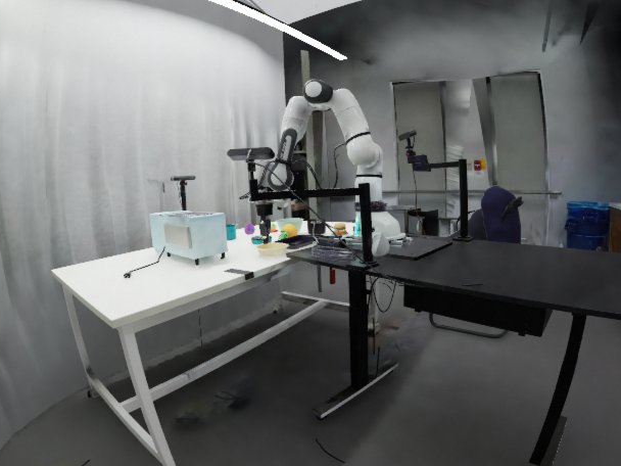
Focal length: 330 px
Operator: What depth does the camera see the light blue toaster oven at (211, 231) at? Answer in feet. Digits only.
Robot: 4.4
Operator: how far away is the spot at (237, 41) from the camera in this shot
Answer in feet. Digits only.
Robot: 7.9
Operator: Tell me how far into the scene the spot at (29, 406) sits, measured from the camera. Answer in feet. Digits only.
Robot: 3.7
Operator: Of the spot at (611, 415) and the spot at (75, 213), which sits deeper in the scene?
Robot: spot at (75, 213)
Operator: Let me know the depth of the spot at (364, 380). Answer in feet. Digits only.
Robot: 5.0
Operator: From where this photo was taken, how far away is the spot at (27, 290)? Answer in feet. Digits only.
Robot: 4.0
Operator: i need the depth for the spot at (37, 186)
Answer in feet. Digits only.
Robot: 4.2
